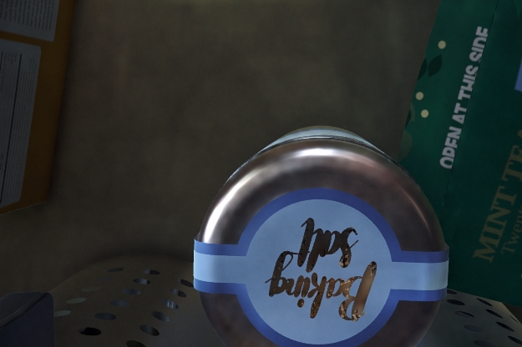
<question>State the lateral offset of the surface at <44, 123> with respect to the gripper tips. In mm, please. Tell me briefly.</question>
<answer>Estimate: 114 millimeters left.</answer>
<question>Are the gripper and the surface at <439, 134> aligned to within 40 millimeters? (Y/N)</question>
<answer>N</answer>
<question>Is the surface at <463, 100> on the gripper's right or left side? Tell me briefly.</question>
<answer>Right, I think.</answer>
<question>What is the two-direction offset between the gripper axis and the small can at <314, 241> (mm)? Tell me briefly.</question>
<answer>0 millimeters right and 7 millimeters up in the gripper's frame.</answer>
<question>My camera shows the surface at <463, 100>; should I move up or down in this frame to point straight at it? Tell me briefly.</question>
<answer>Up, as the camera sees it.</answer>
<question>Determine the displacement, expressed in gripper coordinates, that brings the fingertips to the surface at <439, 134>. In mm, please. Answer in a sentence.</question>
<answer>The fingertips will meet the surface at <439, 134> after a gripper-frame move of 40 millimeters right, 31 millimeters up and 94 millimeters forward.</answer>
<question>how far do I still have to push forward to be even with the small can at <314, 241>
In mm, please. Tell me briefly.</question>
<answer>Estimated 42 millimeters.</answer>
